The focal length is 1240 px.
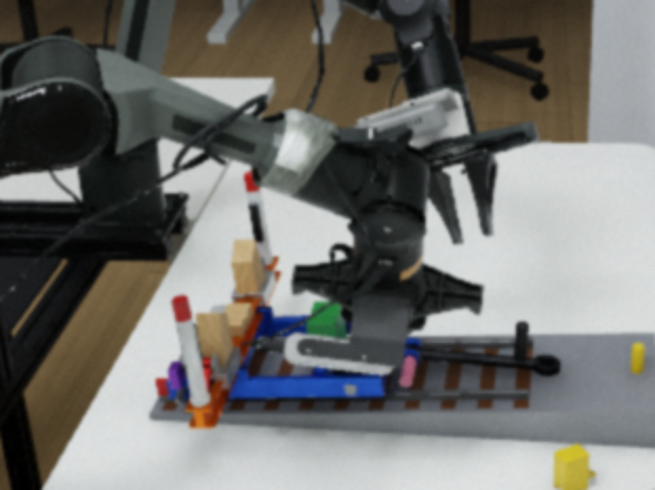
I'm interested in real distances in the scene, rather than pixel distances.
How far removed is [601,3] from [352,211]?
164.9 centimetres

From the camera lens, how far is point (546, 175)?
1.660 meters

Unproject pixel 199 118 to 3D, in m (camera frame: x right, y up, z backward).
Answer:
(-0.087, 0.086, -0.846)

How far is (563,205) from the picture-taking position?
5.175 ft

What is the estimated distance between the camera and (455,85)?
3.770 feet

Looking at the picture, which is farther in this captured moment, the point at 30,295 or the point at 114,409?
the point at 30,295

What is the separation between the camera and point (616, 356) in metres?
1.187

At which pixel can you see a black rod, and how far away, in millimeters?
(523, 362), 1178 millimeters

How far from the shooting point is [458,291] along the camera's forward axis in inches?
41.31

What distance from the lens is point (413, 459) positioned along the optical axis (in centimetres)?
112.9

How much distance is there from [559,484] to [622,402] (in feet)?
0.348

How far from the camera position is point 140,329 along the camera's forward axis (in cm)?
136.4

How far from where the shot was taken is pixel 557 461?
1.062 meters

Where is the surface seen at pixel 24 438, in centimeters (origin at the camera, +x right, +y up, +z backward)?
(-39.7, -25.4, -164.7)

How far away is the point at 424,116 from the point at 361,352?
22.7cm

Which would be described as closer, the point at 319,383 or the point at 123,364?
the point at 319,383

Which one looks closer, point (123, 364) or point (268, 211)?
point (123, 364)

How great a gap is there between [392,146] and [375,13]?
1.071ft

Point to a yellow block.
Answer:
(573, 478)
